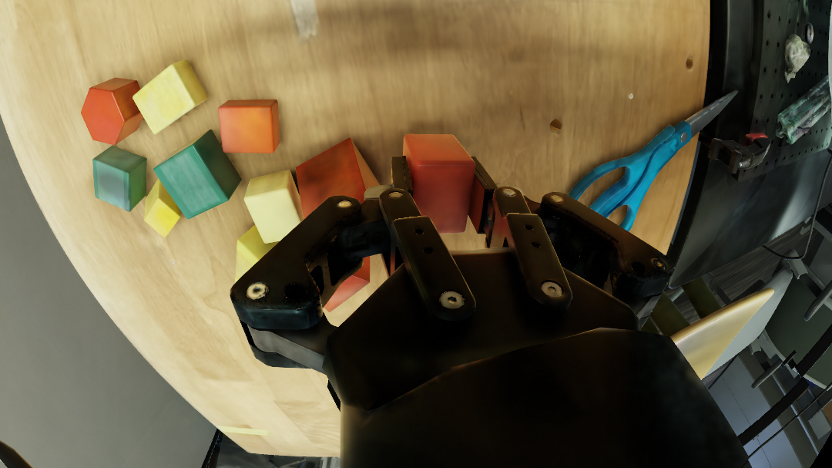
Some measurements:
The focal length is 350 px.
### I want to touch the small red block at (243,134). How should I move, in my own frame? [m] Answer in JSON. Count right and up and forward as positive.
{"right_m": -0.103, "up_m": 0.016, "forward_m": 0.026}

### Looking at the gripper, is the green block at (188,183) off to its left or its right? Answer in JSON.
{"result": "left"}

### If I wanted my jaws lined up with the red hexagonal block at (104,117), how far would I slide sideways? [m] Answer in JSON. Count right as positive.
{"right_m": -0.193}

### gripper to the yellow rectangular block at (162,112): go left or go right? Answer in JSON.
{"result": "left"}

### Work out how far the gripper fingertips are from the blue scissors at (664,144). [m] Answer in JSON.
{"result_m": 0.190}

### Please report the up or down distance, in the wrist camera image, between the gripper's pointing line and the green block at (188,183). [m] Answer in JSON. Positive means up.
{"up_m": -0.009}

### To aim the TCP right at the red hexagonal block at (104,117), is that up or down in the image? Answer in JSON.
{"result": "up"}

### Would moving the gripper 0.05 meters in its pointing direction leave it still before the yellow rectangular block at (162,112)? Answer in JSON.
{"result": false}

